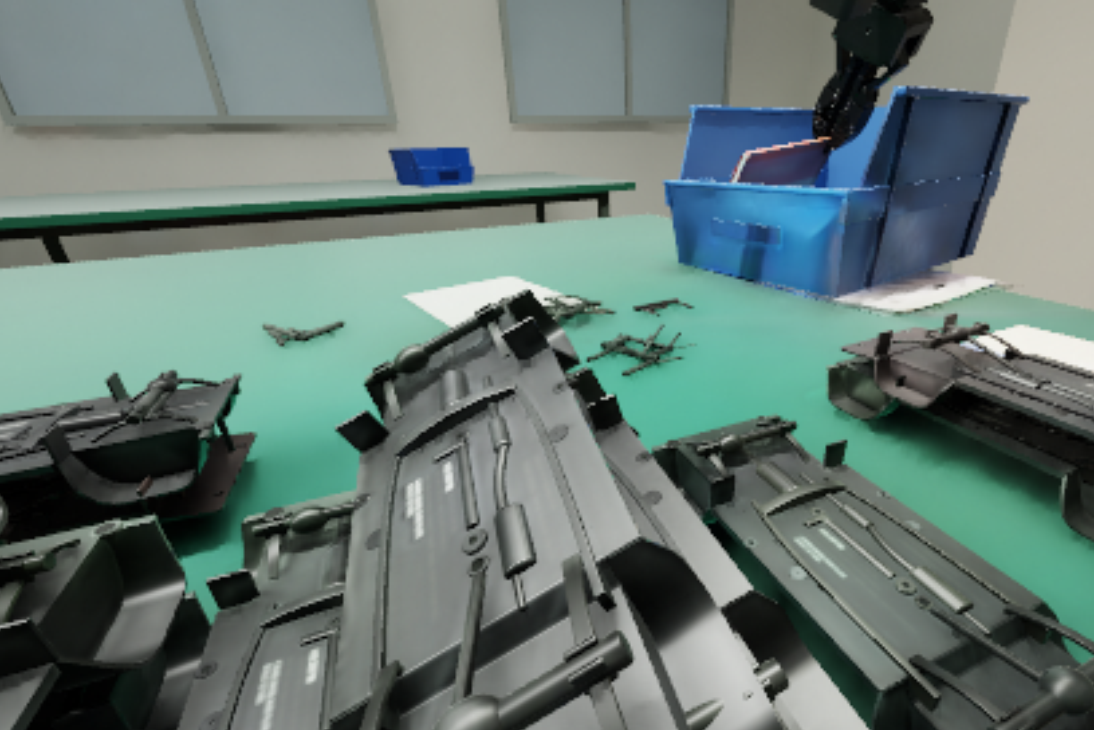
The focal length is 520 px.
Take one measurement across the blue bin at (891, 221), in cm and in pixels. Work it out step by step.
Actual size ≈ 41.3 cm
Edge pixels: (670, 210), (999, 179)
Apparent size = √((999 − 670)² + (210 − 179)²) = 330 px
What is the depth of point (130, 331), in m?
0.488
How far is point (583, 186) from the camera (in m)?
2.102
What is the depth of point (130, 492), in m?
0.209
